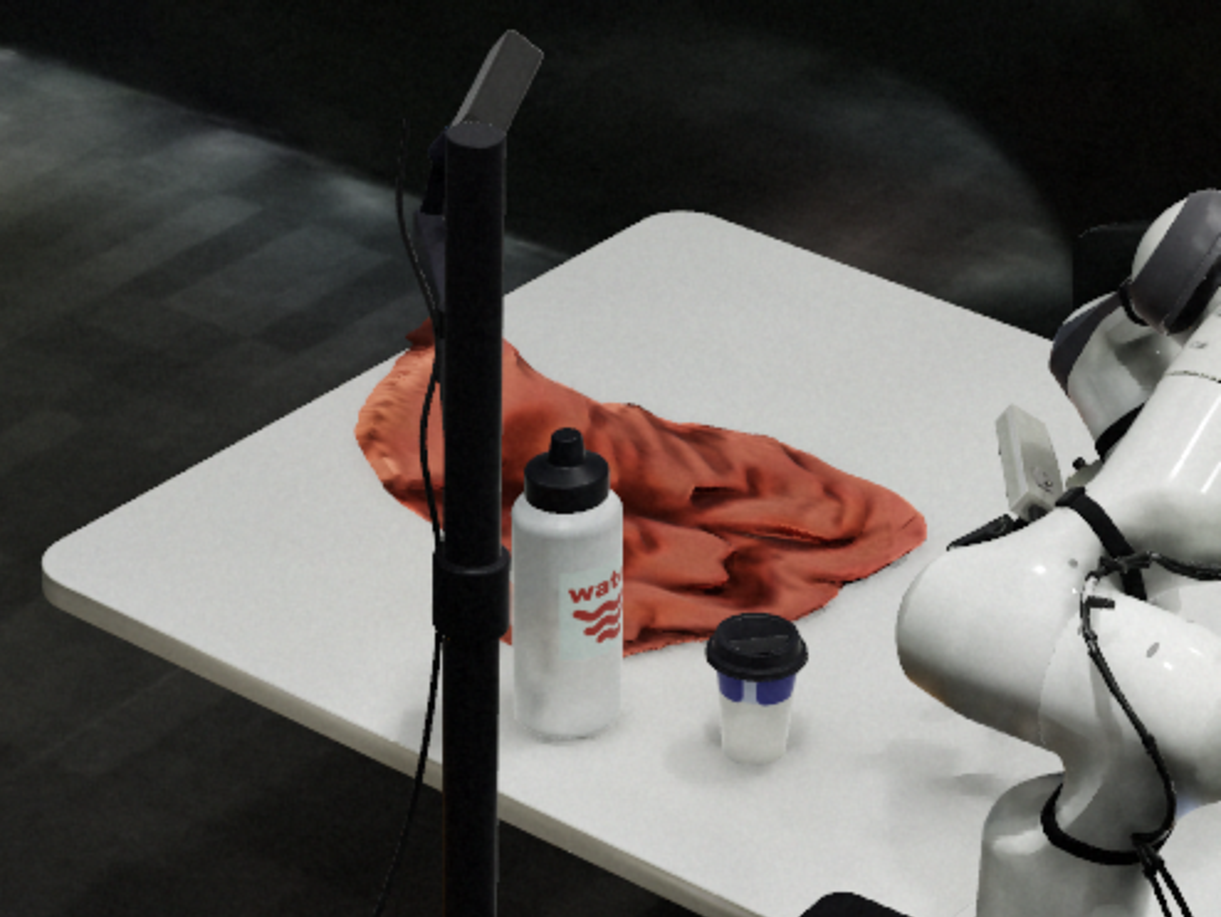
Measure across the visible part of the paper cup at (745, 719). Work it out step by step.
Actual size: about 5.6 cm
Edge pixels: (719, 719), (790, 719)
Size in pixels = 790 - 719 = 71 px
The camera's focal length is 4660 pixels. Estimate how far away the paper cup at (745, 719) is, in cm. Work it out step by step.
Distance = focal length * actual size / size in pixels = 4660 * 5.6 / 71 = 367.5 cm
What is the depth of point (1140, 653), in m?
2.833
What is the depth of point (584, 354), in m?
4.304
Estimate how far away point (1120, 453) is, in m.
2.928
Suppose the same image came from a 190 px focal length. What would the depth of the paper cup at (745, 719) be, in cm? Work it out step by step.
Distance = focal length * actual size / size in pixels = 190 * 5.6 / 71 = 15.0 cm
